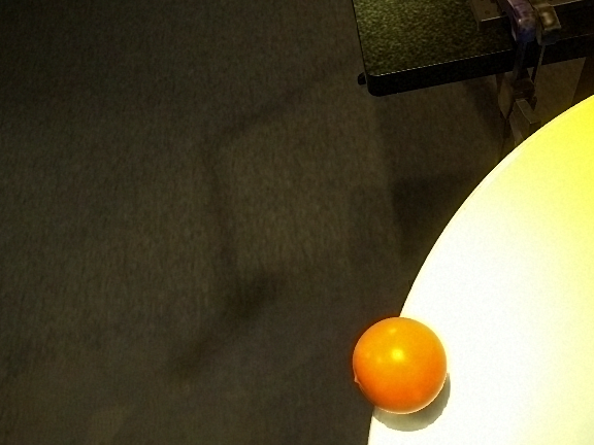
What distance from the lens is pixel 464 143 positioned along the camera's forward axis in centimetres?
183.7

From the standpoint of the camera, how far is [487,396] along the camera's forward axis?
440 millimetres

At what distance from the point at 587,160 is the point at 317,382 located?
45.86 inches

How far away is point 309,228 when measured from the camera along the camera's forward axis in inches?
71.02

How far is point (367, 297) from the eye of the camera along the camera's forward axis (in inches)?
64.71

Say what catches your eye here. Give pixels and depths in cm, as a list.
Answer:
- orange ball (404, 354): 40.0 cm

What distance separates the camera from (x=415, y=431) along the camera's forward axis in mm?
439

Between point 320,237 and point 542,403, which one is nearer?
point 542,403

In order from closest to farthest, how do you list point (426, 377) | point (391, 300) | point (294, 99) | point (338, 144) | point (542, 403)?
point (426, 377), point (542, 403), point (391, 300), point (338, 144), point (294, 99)

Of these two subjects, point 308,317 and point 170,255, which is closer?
point 308,317

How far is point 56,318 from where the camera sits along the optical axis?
1.840m

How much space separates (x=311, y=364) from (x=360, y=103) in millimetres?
951

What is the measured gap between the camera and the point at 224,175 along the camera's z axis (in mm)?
1986

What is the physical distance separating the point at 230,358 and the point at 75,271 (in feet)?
2.117

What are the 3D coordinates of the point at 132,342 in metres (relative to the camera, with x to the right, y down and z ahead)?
(-0.493, 0.361, 1.738)

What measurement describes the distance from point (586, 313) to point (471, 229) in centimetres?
12.0

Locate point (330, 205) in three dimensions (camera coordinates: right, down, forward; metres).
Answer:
(0.109, -0.055, 1.830)

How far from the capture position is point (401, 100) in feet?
6.514
